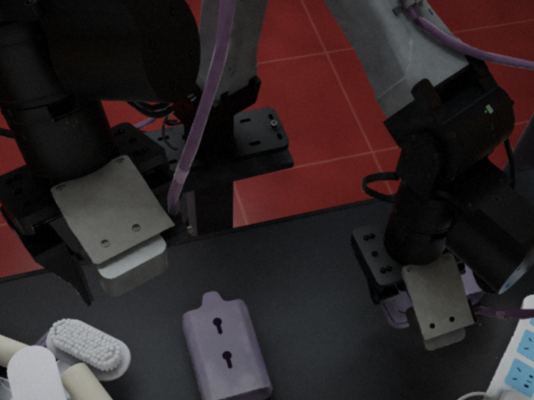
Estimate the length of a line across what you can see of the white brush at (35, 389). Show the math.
True size ~ 4.8 cm
Endpoints: (12, 396), (62, 383)
Size in pixels = sqrt((62 - 12)**2 + (396 - 383)**2) = 52 px
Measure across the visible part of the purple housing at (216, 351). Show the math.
True size ~ 7.4 cm
Endpoints: (191, 358), (257, 340)
Size in pixels = sqrt((257 - 191)**2 + (358 - 340)**2) = 68 px
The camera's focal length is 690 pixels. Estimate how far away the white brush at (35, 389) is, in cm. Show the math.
Distance from the camera = focal length * true size / size in pixels = 690 * 4.8 / 52 = 63.7 cm
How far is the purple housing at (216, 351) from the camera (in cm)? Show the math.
Distance from the camera = focal length * true size / size in pixels = 690 * 7.4 / 68 = 75.1 cm
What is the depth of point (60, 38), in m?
0.354
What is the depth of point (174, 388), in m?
0.750
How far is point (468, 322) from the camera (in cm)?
62.0
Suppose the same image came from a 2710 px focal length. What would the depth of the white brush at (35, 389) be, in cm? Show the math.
Distance from the camera = focal length * true size / size in pixels = 2710 * 4.8 / 52 = 250.2 cm
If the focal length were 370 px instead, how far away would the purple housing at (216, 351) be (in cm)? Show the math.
Distance from the camera = focal length * true size / size in pixels = 370 * 7.4 / 68 = 40.3 cm
